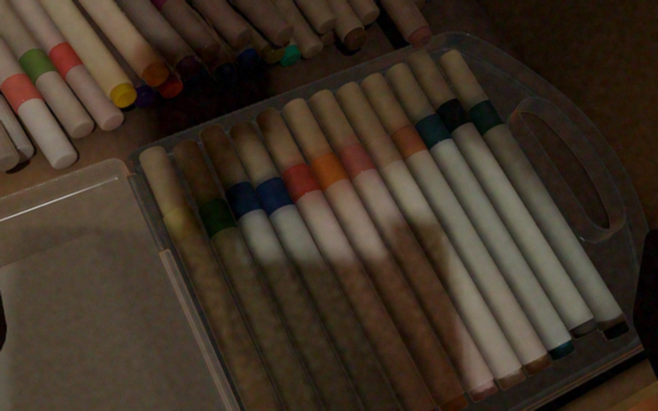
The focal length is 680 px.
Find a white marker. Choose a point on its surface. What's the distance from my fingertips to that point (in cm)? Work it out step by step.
Where the fingertips would meet: pixel (315, 284), depth ≈ 9.5 cm
White marker: pixel (391, 344), depth ≈ 22.6 cm
Forward = object depth − fingertip depth = 22.6 − 9.5 = 13.1 cm
Right of the fingertips ≈ 2.3 cm
Down from the fingertips ≈ 3.5 cm
Straight-line distance = √(forward² + right² + down²) = √(13.1² + 2.3² + 3.5²) = 13.8 cm
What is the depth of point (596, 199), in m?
0.27
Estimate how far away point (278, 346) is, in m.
0.22
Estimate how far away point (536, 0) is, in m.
0.27
